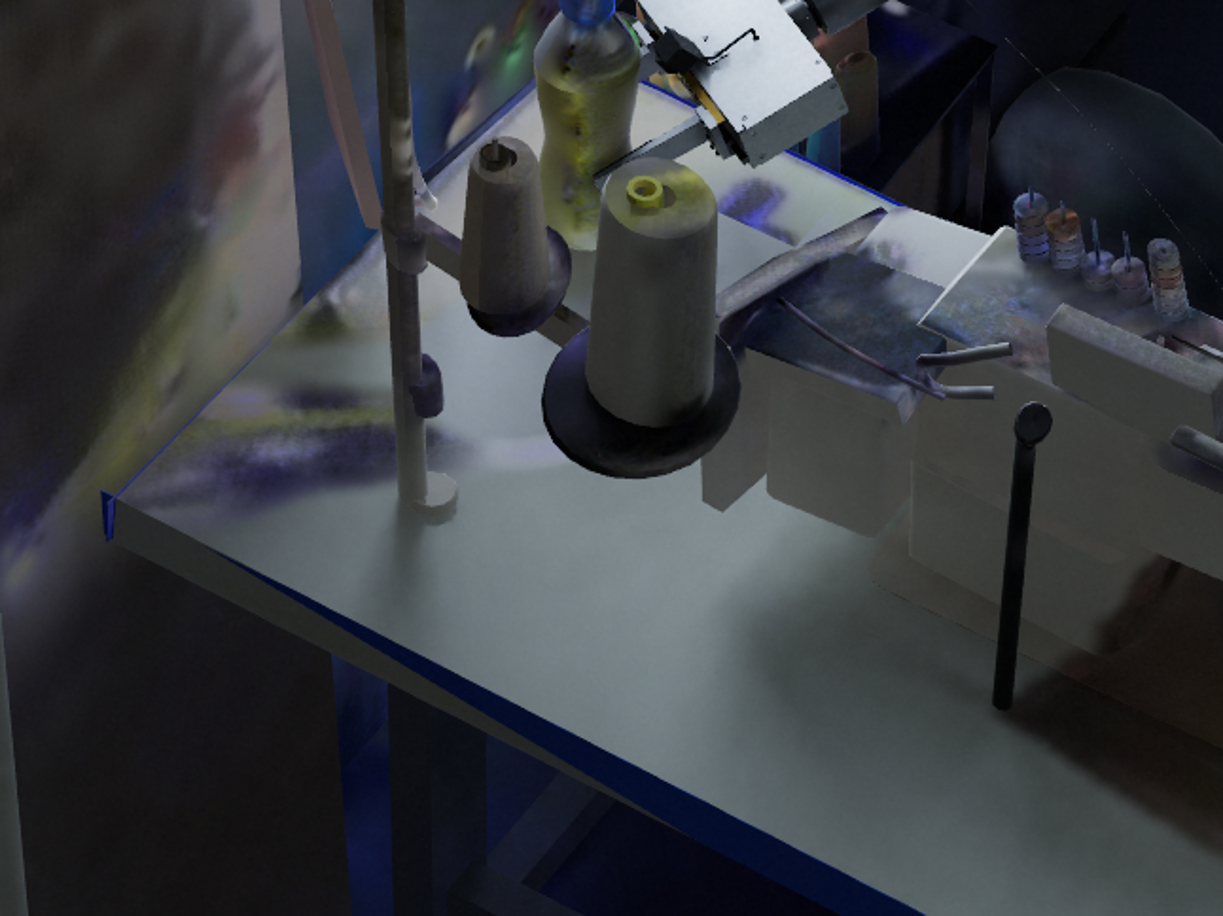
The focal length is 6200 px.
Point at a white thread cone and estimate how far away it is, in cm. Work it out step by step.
Pixel: (671, 264)
Edges: (647, 425), (658, 158)
Span in the image = √((658 - 647)² + (425 - 158)²) = 267 px
True span ≈ 18.1 cm
Depth = focal length · true span / span in the image = 6200 · 18.1 / 267 = 420.3 cm
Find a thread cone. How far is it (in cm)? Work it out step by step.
Pixel: (514, 267)
Edges: (504, 136), (504, 313)
Span in the image = 313 - 136 = 177 px
True span ≈ 12.1 cm
Depth = focal length · true span / span in the image = 6200 · 12.1 / 177 = 423.8 cm
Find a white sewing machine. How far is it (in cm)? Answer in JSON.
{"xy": [883, 334], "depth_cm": 426.4}
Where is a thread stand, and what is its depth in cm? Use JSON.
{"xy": [407, 260], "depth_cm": 422.6}
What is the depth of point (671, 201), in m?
4.059
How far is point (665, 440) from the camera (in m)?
4.085
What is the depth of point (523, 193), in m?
4.092
